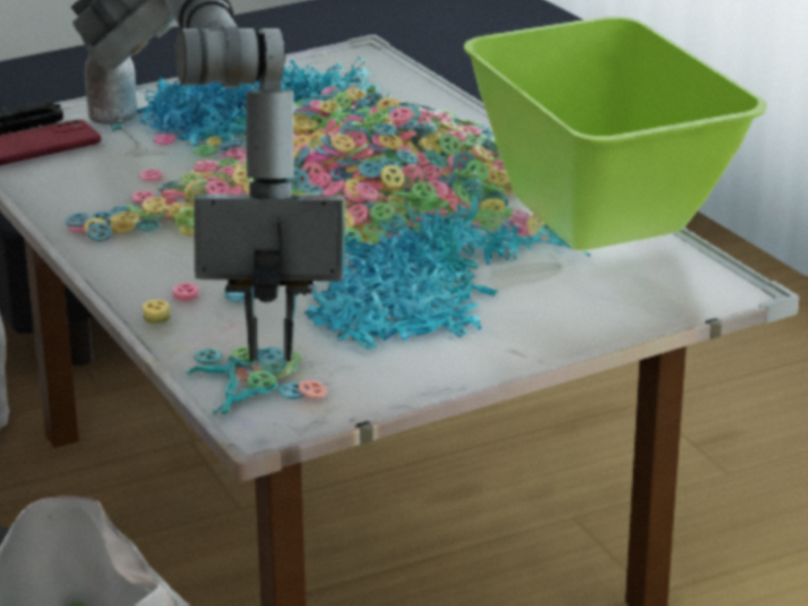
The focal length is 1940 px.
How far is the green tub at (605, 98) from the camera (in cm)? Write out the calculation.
Actual span ≈ 32.8 cm
Edges: (498, 151), (762, 98)
Span in pixels = √((762 − 498)² + (151 − 98)²) = 269 px
Depth = focal length × actual span / span in pixels = 1940 × 32.8 / 269 = 236.6 cm
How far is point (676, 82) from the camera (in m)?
2.341
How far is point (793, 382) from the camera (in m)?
2.955
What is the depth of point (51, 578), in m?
2.185
